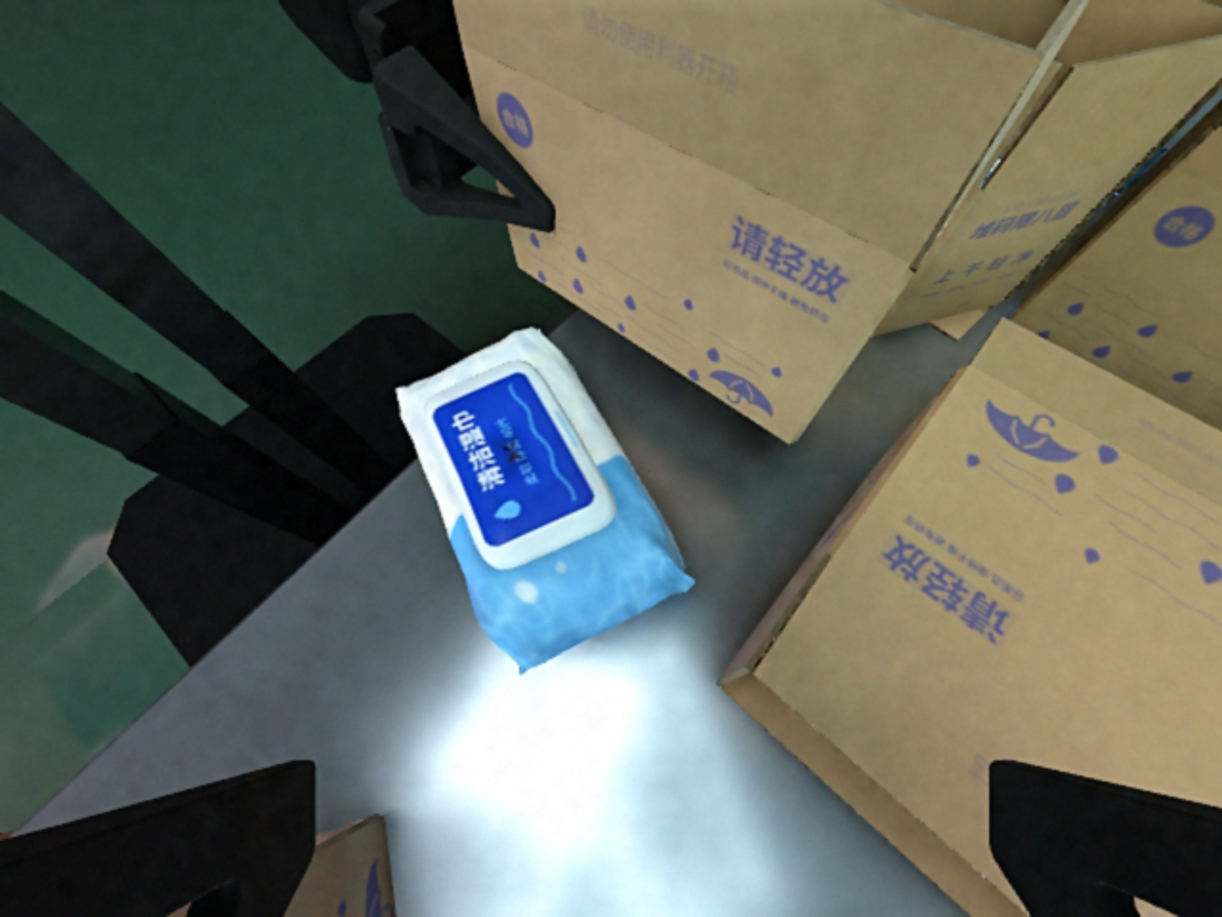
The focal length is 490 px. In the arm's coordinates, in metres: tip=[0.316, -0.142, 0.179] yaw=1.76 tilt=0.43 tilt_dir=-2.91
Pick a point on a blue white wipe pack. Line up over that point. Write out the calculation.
Blue white wipe pack: at (550, 516)
Going straight down, the gripper lands at: (631, 724)
Error right in the image ~ -0.033 m
Error up in the image ~ 0.081 m
Image right, in the arm's axes = (cos(yaw), sin(yaw)) = (cos(1.76), sin(1.76)) = (-0.188, 0.982)
Image up, in the arm's axes = (-sin(yaw), cos(yaw)) = (-0.982, -0.188)
Move = error right * image right + error up * image up = -0.033 * (-0.188, 0.982) + 0.081 * (-0.982, -0.188) = (-0.073, -0.048) m
Target = tip + move = (0.316, -0.142) + (-0.073, -0.048) = (0.243, -0.190) m
Length of the move = sqrt((-0.073)**2 + (-0.048)**2) = 0.087 m
Already lined up (within 0.02 m)? 0.087 >= 0.02, so no
